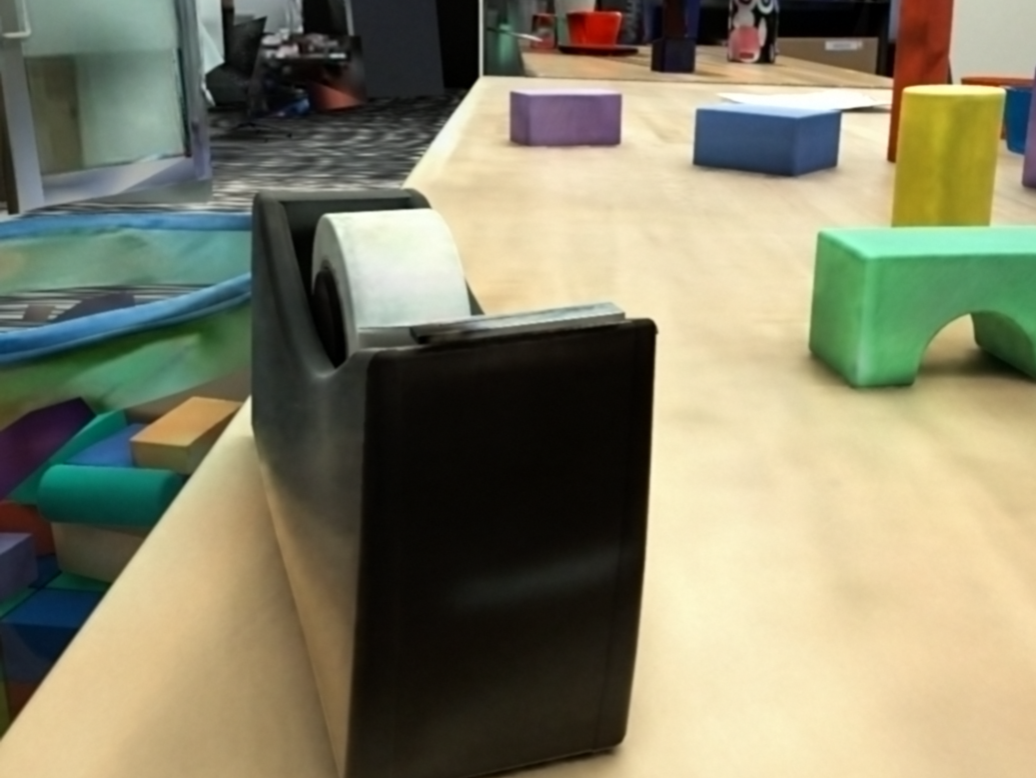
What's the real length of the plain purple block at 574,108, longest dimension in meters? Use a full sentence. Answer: Based on the photo, the length of the plain purple block at 574,108 is estimated at 0.083 m.
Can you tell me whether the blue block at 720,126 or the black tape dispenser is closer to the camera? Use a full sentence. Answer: From the camera's viewpoint, the closer of the blue block at 720,126 and the black tape dispenser is the black tape dispenser.
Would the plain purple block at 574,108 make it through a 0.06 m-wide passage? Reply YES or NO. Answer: YES
